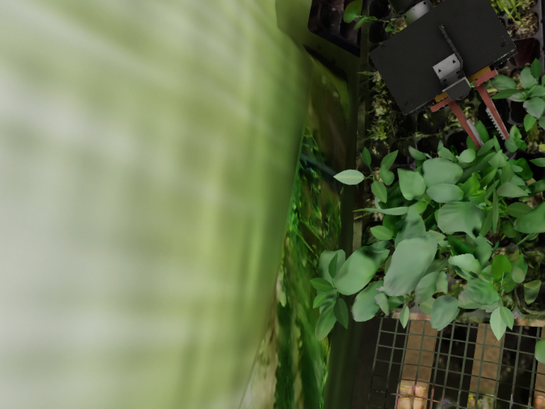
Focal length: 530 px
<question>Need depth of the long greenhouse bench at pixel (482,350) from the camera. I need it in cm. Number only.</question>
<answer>72.5</answer>
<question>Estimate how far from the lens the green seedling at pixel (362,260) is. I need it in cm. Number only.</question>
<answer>66.7</answer>
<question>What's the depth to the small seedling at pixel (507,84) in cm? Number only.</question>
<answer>65.6</answer>
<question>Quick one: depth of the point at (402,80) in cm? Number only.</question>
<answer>63.2</answer>
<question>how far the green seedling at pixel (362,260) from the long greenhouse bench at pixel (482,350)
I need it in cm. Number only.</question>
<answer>22.5</answer>
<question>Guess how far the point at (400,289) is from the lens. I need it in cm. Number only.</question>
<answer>59.4</answer>
